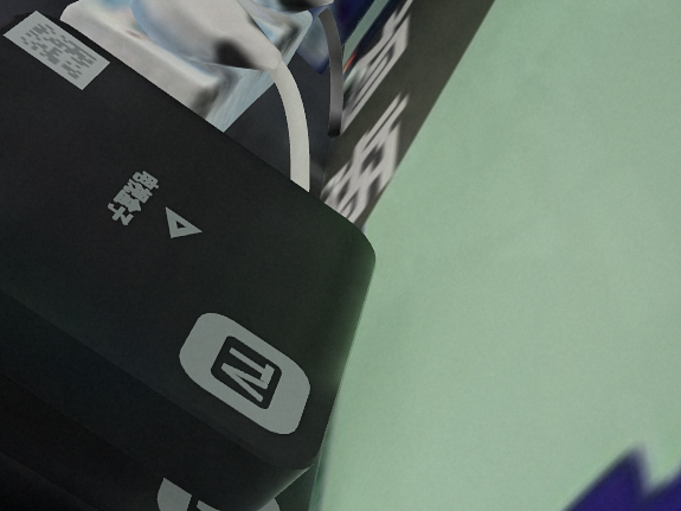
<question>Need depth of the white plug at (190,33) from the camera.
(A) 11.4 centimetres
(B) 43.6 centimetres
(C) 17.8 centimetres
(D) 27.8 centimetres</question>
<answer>(B) 43.6 centimetres</answer>
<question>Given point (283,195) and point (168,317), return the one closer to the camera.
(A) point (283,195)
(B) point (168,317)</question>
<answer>(B) point (168,317)</answer>
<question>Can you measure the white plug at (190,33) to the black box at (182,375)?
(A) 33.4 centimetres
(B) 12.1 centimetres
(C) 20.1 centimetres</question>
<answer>(C) 20.1 centimetres</answer>
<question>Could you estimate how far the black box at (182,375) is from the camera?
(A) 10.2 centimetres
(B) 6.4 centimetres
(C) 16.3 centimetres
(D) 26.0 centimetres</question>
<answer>(D) 26.0 centimetres</answer>
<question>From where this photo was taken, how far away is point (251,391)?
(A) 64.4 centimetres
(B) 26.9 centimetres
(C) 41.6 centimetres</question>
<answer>(B) 26.9 centimetres</answer>
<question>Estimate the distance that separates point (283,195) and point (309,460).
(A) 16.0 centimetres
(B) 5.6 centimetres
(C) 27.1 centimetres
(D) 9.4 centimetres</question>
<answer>(D) 9.4 centimetres</answer>
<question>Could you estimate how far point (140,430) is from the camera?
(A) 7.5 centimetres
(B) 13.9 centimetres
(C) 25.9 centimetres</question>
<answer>(C) 25.9 centimetres</answer>
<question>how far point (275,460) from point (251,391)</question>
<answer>1.7 centimetres</answer>
